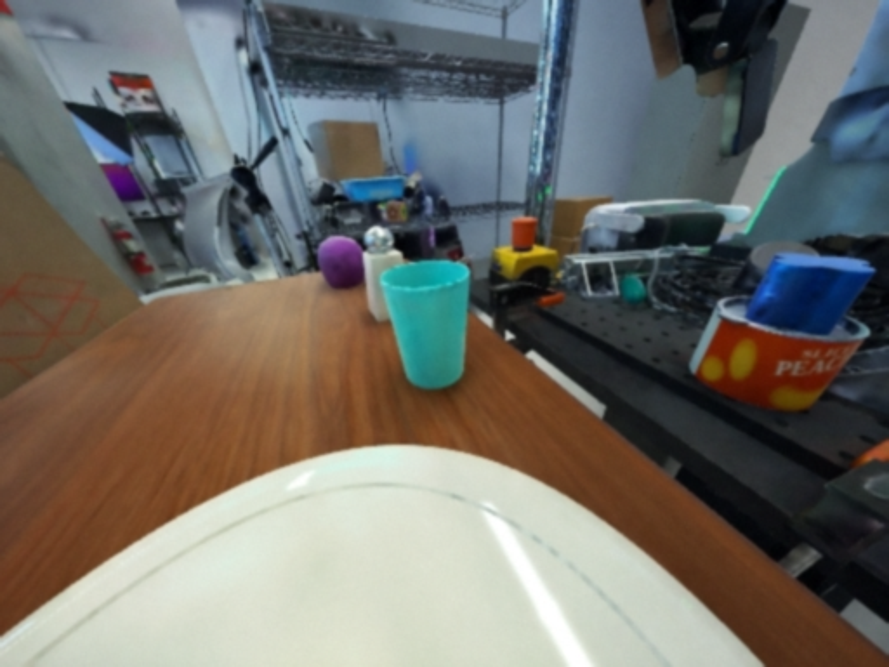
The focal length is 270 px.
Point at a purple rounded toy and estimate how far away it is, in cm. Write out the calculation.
Location: (337, 271)
Opposite edges: (341, 236), (341, 287)
Size in the image = 287 − 236 = 51 px
Physical size ≈ 6.1 cm
Distance from the camera = focal length × physical size / size in the image = 270 × 6.1 / 51 = 32.3 cm
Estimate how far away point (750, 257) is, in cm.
25.2
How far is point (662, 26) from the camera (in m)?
0.118
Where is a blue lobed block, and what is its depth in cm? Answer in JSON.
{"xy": [804, 282], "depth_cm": 15.9}
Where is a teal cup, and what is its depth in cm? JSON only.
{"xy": [429, 350], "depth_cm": 14.5}
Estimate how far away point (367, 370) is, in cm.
18.5
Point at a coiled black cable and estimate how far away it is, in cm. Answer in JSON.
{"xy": [707, 287], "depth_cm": 27.4}
